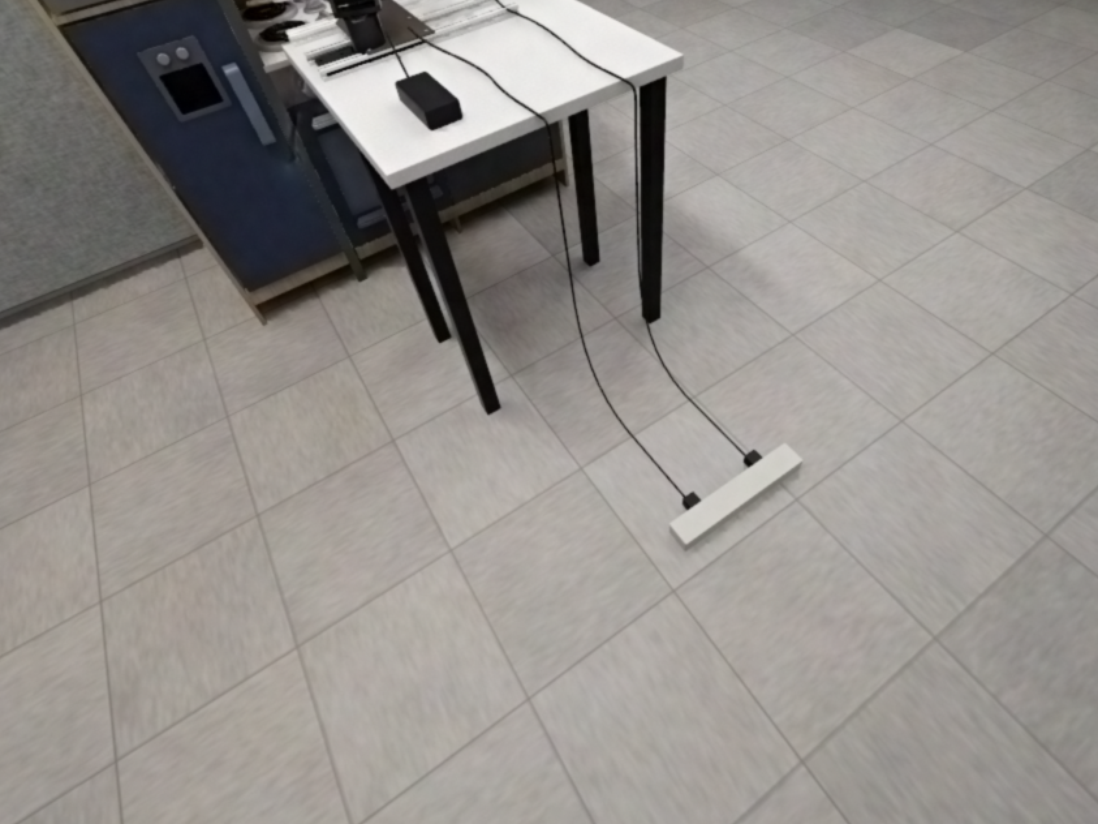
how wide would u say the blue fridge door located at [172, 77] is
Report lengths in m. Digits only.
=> 0.26
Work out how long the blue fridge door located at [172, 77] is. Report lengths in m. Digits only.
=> 0.63
